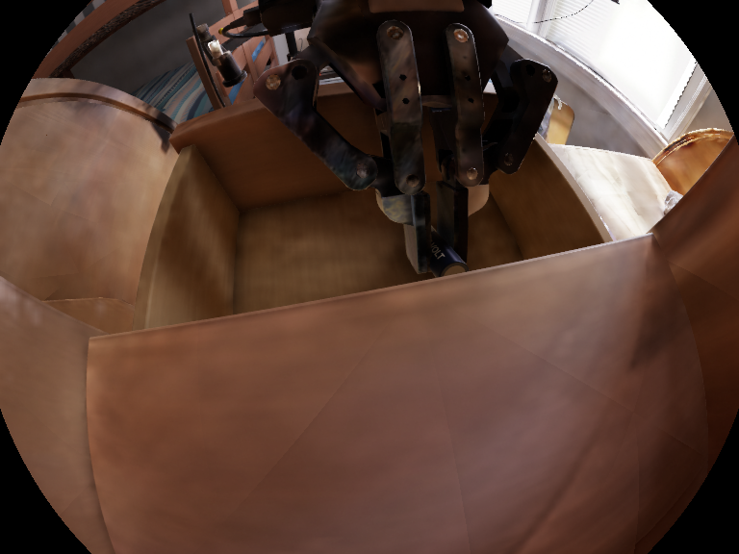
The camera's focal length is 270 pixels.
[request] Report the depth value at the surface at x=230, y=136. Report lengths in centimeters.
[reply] 11.6 cm
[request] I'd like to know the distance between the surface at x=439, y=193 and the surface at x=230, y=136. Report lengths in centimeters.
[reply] 11.2 cm
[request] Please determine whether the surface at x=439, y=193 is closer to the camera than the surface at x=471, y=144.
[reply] nope
